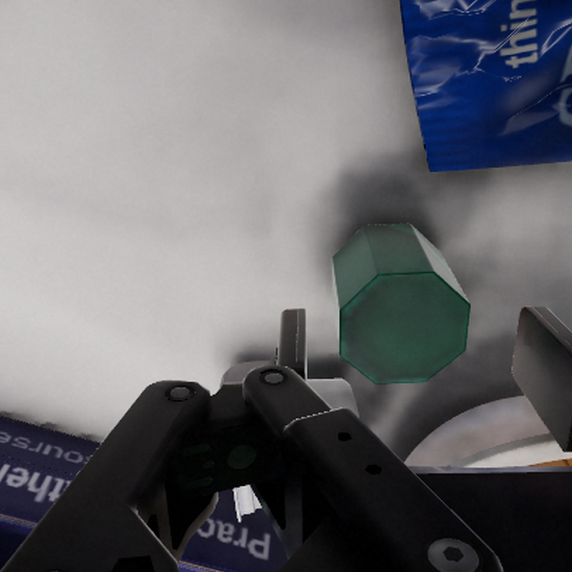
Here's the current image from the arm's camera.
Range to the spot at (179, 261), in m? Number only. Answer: 0.209
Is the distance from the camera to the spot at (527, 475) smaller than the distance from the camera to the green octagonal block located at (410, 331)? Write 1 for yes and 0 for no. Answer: 1
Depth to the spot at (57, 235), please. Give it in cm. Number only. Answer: 20.6
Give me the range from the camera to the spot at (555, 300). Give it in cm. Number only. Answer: 21.4
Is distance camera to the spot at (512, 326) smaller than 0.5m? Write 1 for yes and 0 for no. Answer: 1
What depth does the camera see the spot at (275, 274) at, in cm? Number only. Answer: 21.1
